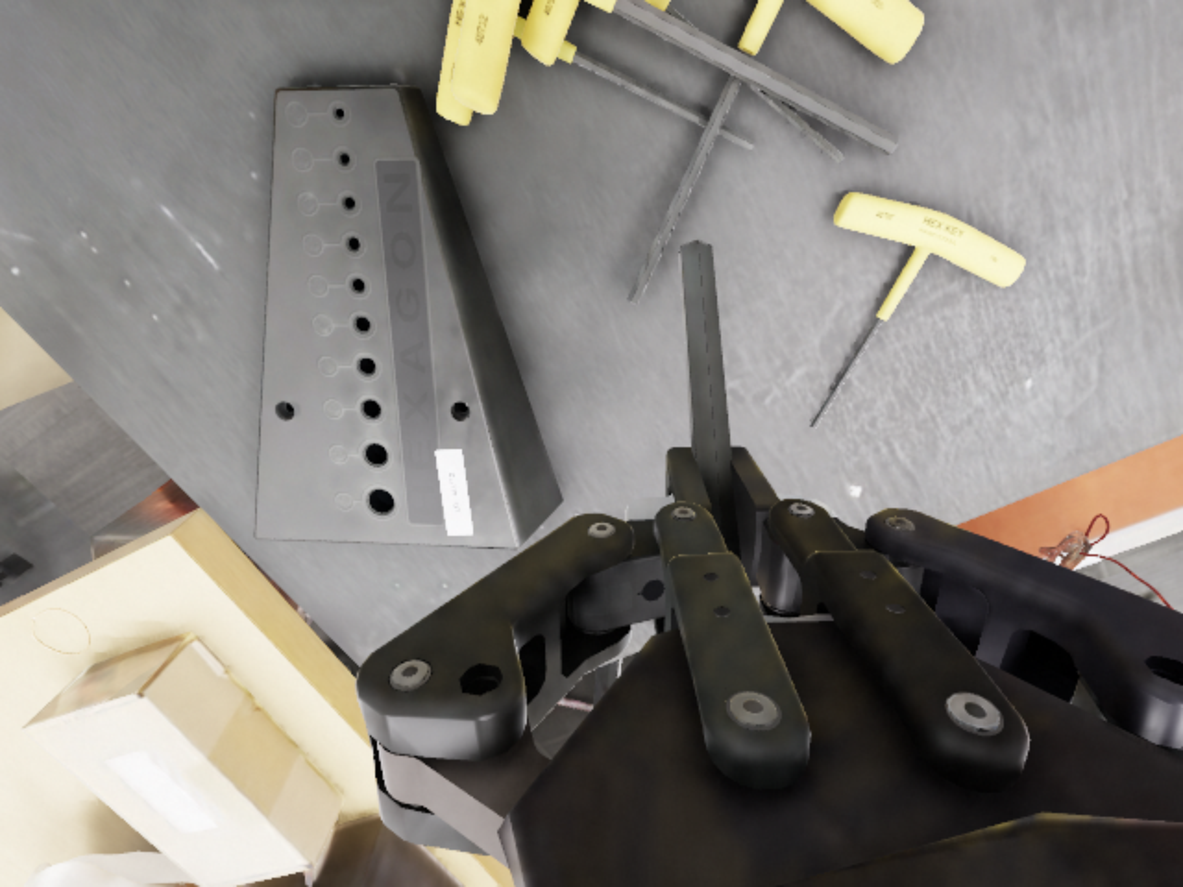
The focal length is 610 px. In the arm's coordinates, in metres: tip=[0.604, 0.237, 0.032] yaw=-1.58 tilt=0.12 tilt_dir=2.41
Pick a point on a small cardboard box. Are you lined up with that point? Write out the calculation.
Small cardboard box: pixel (178, 732)
Going straight down, the gripper lands at: (678, 348)
Error right in the image ≈ -0.259 m
Error up in the image ≈ -0.195 m
Image right, in the arm's axes = (cos(yaw), sin(yaw)) = (cos(-1.58), sin(-1.58)) = (-0.009, -1.000)
Image up, in the arm's axes = (-sin(yaw), cos(yaw)) = (1.000, -0.009)
Move = error right × image right + error up × image up = -0.259 × (-0.009, -1.000) + (-0.195) × (1.000, -0.009) = (-0.193, 0.261) m
Goal = tip + move = (0.604, 0.237) + (-0.193, 0.261) = (0.411, 0.498) m
Length of the move = √((-0.193)² + 0.261²) = 0.325 m
Lined up (within 0.02 m)? 0.325 ≥ 0.02, so no
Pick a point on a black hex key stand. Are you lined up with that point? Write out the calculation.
Black hex key stand: pixel (355, 226)
Going straight down, the gripper lands at: (678, 348)
Error right in the image ≈ -0.136 m
Error up in the image ≈ 0.056 m
Image right, in the arm's axes = (cos(yaw), sin(yaw)) = (cos(-1.58), sin(-1.58)) = (-0.009, -1.000)
Image up, in the arm's axes = (-sin(yaw), cos(yaw)) = (1.000, -0.009)
Move = error right × image right + error up × image up = -0.136 × (-0.009, -1.000) + 0.056 × (1.000, -0.009) = (0.057, 0.135) m
Goal = tip + move = (0.604, 0.237) + (0.057, 0.135) = (0.661, 0.372) m
Length of the move = √(0.057² + 0.135²) = 0.147 m
Lined up (within 0.02 m)? 0.147 ≥ 0.02, so no
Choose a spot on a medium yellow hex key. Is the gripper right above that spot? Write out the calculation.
Medium yellow hex key: pixel (740, 69)
Going straight down, the gripper lands at: (678, 348)
Error right in the image ≈ 0.014 m
Error up in the image ≈ 0.109 m
Image right, in the arm's axes = (cos(yaw), sin(yaw)) = (cos(-1.58), sin(-1.58)) = (-0.009, -1.000)
Image up, in the arm's axes = (-sin(yaw), cos(yaw)) = (1.000, -0.009)
Move = error right × image right + error up × image up = 0.014 × (-0.009, -1.000) + 0.109 × (1.000, -0.009) = (0.109, -0.015) m
Goal = tip + move = (0.604, 0.237) + (0.109, -0.015) = (0.713, 0.222) m
Length of the move = √(0.109² + (-0.015)²) = 0.110 m
Lined up (within 0.02 m)? 0.110 ≥ 0.02, so no
